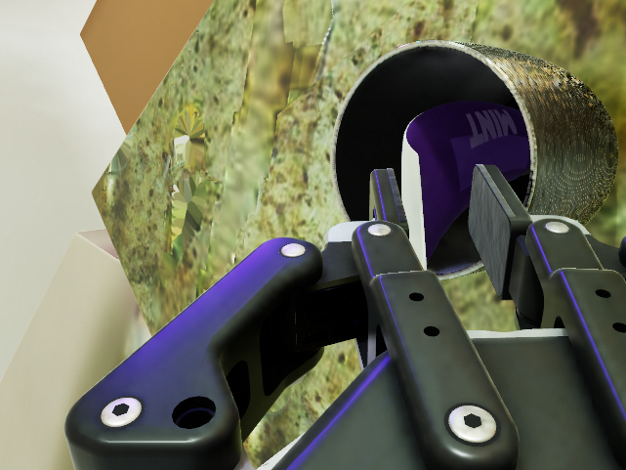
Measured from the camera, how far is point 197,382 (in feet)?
0.293

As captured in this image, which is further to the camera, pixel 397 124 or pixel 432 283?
pixel 397 124

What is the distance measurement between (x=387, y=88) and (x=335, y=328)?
123 millimetres

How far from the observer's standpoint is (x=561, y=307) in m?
0.100

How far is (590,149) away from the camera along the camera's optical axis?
194 millimetres

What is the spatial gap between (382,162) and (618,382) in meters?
0.171

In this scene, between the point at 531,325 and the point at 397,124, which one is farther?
the point at 397,124

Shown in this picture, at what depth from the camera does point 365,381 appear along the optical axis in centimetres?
9.1

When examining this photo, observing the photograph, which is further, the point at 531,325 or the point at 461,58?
the point at 461,58

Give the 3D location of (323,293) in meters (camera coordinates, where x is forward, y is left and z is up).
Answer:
(0.120, -0.002, -0.012)

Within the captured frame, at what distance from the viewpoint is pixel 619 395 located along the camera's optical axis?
0.077 m

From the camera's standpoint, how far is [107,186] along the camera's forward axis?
1.785 feet

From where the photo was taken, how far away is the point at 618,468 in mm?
75

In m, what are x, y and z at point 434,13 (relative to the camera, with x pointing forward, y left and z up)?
(0.301, -0.064, 0.117)

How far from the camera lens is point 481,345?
0.317 ft

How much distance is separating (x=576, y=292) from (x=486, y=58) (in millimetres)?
97

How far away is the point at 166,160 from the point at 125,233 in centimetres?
9.2

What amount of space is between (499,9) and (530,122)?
13.9 centimetres

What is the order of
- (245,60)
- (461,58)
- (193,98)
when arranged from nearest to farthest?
(461,58) < (245,60) < (193,98)

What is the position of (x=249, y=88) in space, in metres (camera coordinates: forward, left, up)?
(0.403, 0.043, 0.101)

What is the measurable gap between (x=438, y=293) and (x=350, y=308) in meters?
0.030

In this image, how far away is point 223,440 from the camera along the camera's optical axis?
8.2 centimetres

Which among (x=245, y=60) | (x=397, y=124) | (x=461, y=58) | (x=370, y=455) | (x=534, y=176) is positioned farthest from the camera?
(x=245, y=60)
